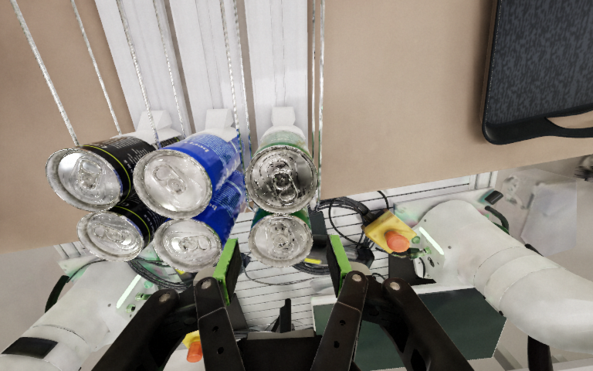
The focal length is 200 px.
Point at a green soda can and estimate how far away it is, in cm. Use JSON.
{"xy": [280, 246], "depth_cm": 16.8}
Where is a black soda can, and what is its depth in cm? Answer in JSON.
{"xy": [72, 170], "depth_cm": 15.5}
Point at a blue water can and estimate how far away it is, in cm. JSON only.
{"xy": [182, 164], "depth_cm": 14.0}
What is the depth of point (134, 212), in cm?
17.9
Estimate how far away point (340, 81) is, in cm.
25.1
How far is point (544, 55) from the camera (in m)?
0.246
